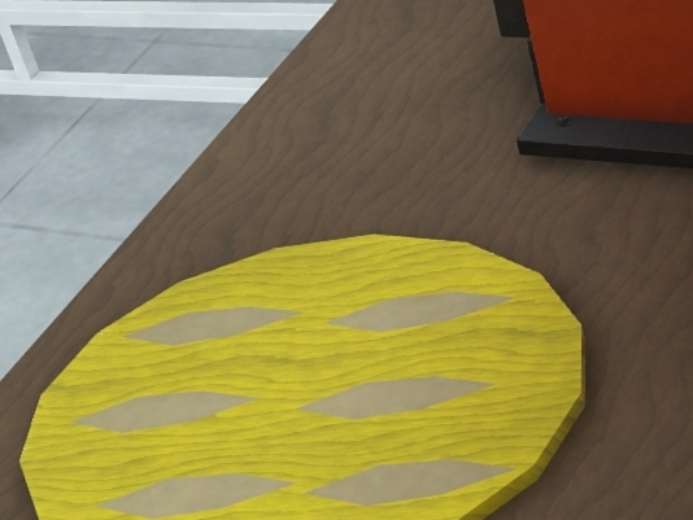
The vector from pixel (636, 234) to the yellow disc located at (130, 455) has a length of 15cm.
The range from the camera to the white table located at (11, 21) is 238cm.
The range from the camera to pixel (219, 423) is 53cm.
